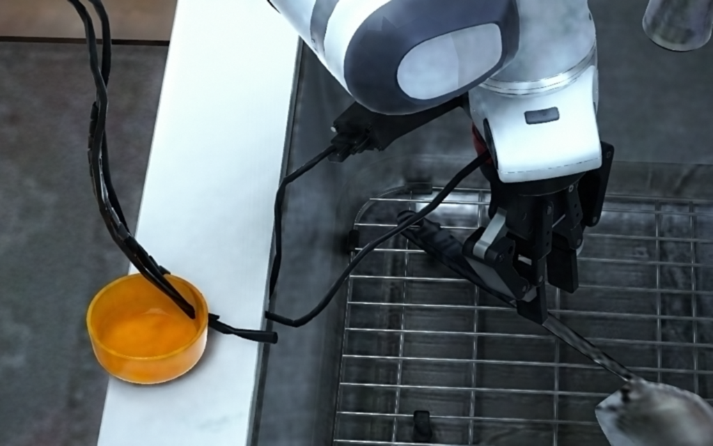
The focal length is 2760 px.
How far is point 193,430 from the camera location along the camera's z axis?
1662mm

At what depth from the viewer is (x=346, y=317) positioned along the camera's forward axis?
202.7cm

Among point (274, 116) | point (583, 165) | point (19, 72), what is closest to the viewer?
point (583, 165)

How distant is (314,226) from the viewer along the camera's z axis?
1959 mm

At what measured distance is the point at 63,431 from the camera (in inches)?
112.46

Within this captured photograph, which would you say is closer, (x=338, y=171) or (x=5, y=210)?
(x=338, y=171)

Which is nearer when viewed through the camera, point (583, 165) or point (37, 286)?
point (583, 165)

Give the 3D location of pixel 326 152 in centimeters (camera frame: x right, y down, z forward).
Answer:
(-1.9, -4.5, 174.2)

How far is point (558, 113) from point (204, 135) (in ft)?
0.910

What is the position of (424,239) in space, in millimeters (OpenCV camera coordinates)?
(51, 12, 2062)

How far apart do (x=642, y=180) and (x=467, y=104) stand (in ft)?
1.366

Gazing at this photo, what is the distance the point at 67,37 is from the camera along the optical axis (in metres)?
3.313

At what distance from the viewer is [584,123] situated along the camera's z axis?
1683 mm

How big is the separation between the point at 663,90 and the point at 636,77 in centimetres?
2.4

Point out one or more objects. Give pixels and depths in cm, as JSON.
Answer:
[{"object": "sink grid", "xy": [419, 417], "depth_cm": 195.1}]

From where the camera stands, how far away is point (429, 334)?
203.7 cm

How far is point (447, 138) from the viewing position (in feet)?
6.912

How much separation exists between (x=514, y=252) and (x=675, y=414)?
201mm
